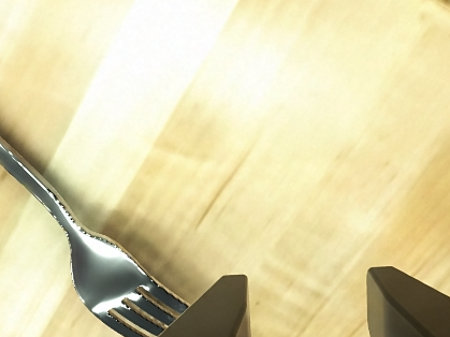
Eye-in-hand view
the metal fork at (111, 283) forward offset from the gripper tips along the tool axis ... 9.7 centimeters
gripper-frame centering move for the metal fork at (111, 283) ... Left by 5.3 centimeters, down by 4.7 centimeters
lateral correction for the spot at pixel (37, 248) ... Left
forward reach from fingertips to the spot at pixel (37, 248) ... 11.8 centimeters
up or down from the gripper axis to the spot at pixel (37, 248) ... Down
